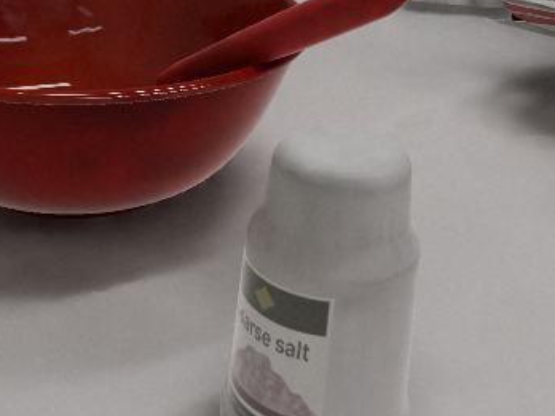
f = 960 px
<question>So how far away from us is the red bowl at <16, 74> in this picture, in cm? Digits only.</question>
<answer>37.8</answer>
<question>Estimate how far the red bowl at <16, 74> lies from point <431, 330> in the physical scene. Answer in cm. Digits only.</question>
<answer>20.2</answer>
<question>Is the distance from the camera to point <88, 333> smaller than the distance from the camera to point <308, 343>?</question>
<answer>Nope</answer>
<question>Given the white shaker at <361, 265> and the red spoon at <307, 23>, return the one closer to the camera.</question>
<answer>white shaker</answer>
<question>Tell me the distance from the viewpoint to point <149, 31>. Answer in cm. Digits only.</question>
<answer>38.8</answer>
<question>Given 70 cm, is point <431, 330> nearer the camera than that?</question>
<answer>Yep</answer>
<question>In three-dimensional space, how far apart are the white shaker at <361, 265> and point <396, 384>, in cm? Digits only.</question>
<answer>3.5</answer>
